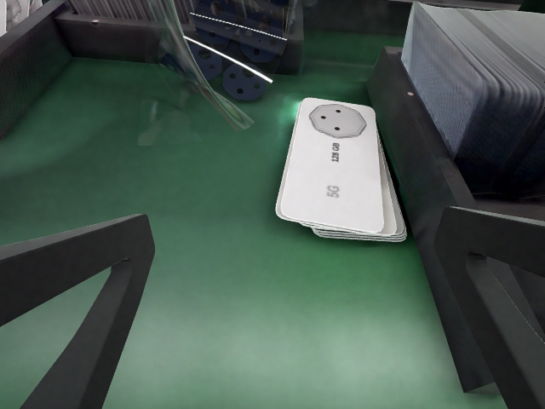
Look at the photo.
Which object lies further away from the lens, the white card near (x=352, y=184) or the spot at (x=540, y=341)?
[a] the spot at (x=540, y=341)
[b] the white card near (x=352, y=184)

[b] the white card near (x=352, y=184)

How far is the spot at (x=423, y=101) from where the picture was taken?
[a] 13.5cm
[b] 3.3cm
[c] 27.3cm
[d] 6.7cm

[c] 27.3cm

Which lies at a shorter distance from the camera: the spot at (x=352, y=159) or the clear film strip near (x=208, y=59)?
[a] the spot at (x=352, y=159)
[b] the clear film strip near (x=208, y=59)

[a] the spot at (x=352, y=159)

